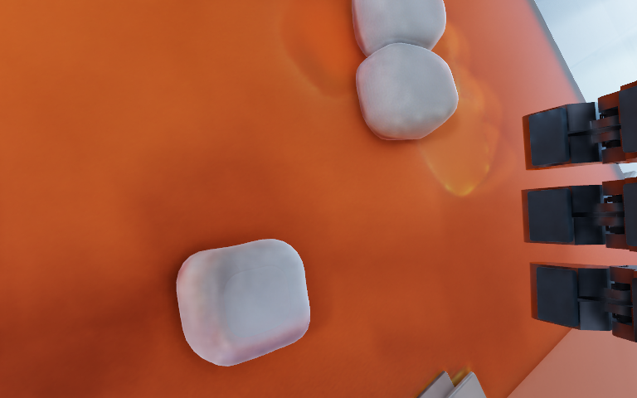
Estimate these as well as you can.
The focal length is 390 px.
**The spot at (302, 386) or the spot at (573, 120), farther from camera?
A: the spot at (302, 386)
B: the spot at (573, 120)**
A

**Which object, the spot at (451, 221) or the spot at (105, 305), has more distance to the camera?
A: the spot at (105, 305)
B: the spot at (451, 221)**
B

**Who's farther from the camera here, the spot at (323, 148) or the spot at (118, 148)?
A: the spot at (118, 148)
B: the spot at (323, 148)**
B

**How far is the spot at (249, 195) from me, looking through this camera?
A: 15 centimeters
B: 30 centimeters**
B

